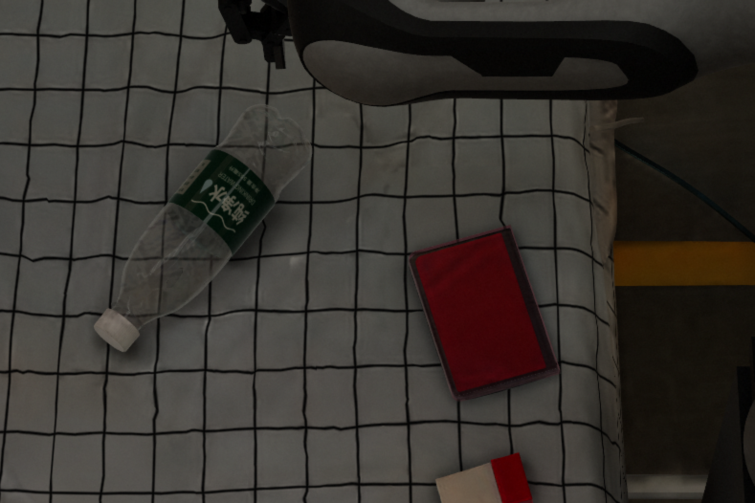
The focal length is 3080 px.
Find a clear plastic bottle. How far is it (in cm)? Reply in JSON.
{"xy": [229, 201], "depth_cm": 228.9}
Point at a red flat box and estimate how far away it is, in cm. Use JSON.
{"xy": [465, 289], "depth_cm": 230.5}
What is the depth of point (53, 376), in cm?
231.0
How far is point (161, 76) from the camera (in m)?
2.400
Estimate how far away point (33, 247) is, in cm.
235.2
